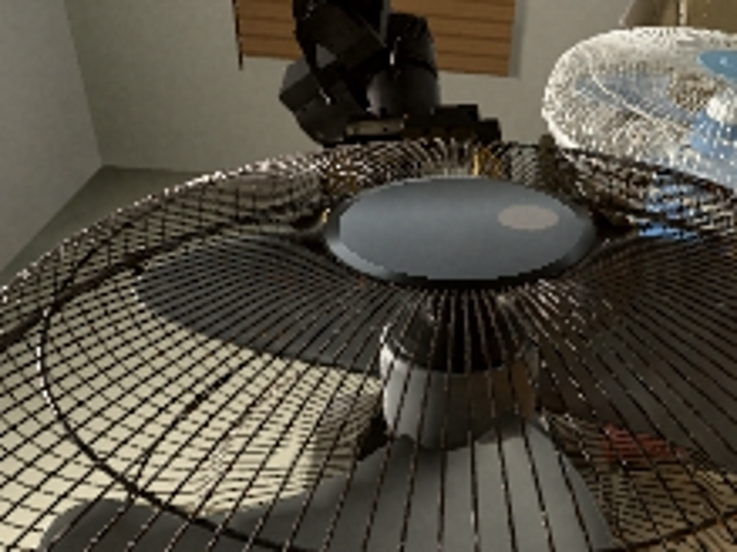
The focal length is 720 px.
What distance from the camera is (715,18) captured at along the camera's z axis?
49.45 inches

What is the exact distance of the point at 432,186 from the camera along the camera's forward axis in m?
0.31

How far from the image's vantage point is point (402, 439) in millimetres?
297

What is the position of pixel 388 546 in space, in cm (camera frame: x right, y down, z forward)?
(0.9, 9.5, 24.7)

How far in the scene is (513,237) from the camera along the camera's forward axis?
264 mm

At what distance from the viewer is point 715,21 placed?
125.9 cm

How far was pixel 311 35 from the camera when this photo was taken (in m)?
0.54

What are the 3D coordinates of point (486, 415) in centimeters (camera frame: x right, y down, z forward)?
(5.0, 5.7, 28.2)

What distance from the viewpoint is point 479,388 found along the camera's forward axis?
27.5cm

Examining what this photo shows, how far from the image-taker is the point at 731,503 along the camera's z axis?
318 mm

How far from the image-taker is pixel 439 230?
0.27 meters

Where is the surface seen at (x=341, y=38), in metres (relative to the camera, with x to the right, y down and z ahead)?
(-0.013, -0.170, 0.537)
